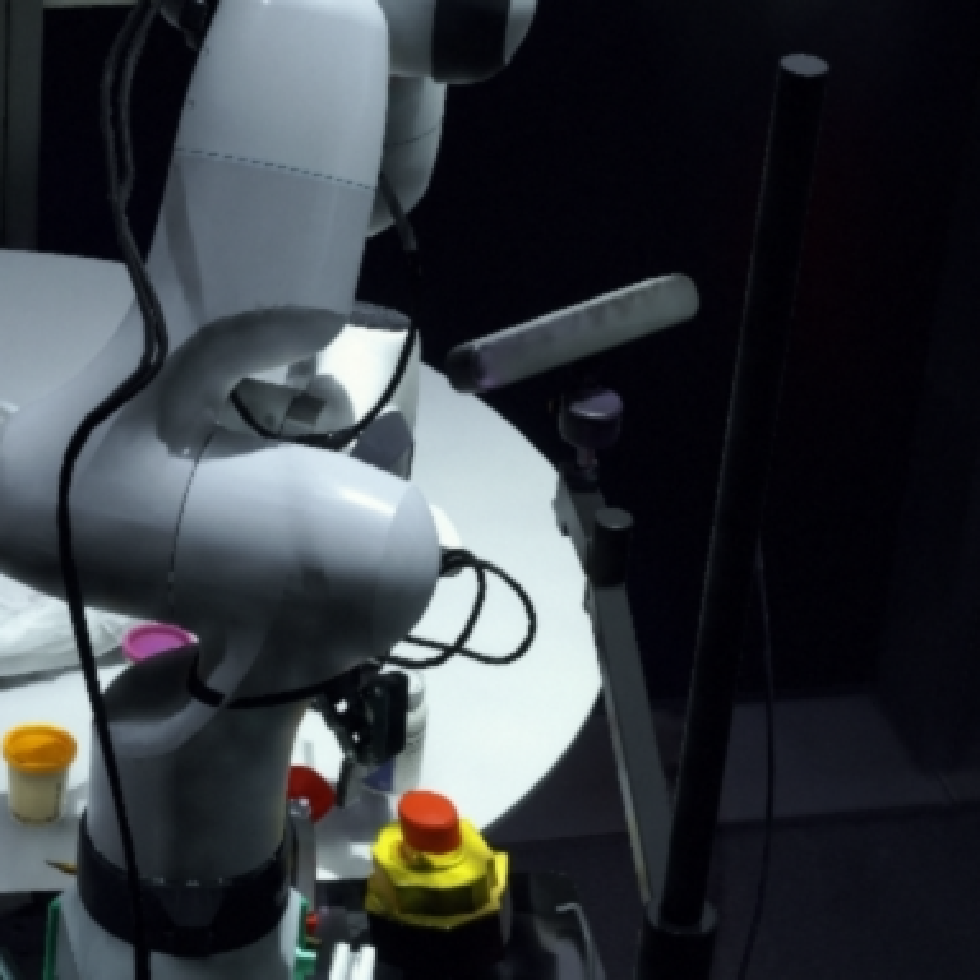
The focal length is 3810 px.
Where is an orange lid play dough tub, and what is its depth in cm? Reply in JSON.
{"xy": [49, 797], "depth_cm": 257.4}
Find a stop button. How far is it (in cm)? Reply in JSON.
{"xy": [422, 930], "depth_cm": 230.4}
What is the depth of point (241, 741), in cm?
204.1
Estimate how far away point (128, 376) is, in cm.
199.5
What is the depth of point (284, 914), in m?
2.14
